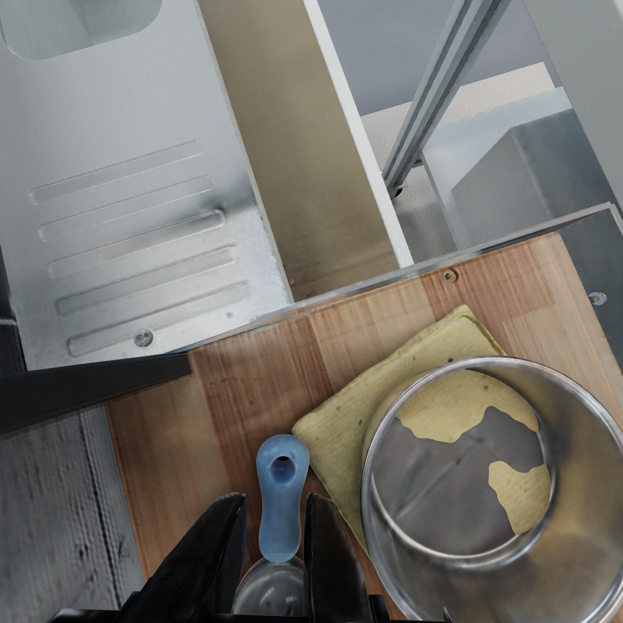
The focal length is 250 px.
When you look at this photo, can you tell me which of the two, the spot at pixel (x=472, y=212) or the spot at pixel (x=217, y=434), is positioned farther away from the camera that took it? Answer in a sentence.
Comparing the spot at pixel (x=217, y=434) and the spot at pixel (x=472, y=212), the more distant object is the spot at pixel (x=472, y=212).

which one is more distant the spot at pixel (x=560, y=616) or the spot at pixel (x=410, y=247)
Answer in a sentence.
When the spot at pixel (x=560, y=616) and the spot at pixel (x=410, y=247) are compared by camera distance, the farther is the spot at pixel (x=410, y=247).

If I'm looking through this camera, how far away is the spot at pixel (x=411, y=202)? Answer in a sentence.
The estimated depth of the spot at pixel (x=411, y=202) from the camera is 0.667 m.

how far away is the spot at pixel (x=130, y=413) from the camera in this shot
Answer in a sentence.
The spot at pixel (x=130, y=413) has a depth from the camera of 0.119 m.

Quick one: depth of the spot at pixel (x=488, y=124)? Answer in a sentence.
The spot at pixel (x=488, y=124) lies at roughly 0.481 m from the camera.

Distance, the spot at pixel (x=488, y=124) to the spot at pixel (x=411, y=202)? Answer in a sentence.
From the spot at pixel (x=488, y=124) to the spot at pixel (x=411, y=202) it is 0.213 m.

